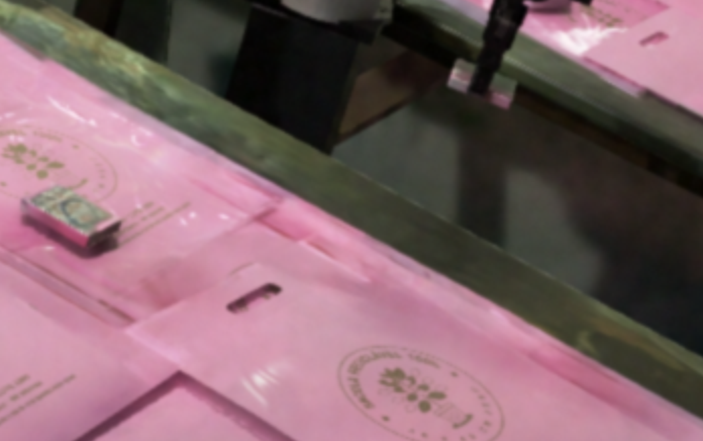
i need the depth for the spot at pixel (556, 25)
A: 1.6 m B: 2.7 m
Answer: B
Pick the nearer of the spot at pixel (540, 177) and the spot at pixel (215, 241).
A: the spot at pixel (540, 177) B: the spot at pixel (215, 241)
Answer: B
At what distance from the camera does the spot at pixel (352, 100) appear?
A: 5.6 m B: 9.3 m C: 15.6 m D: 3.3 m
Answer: D
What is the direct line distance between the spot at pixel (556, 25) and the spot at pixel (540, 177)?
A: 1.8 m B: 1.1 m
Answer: B
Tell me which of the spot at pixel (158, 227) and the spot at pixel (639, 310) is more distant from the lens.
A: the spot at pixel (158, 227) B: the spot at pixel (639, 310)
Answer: B
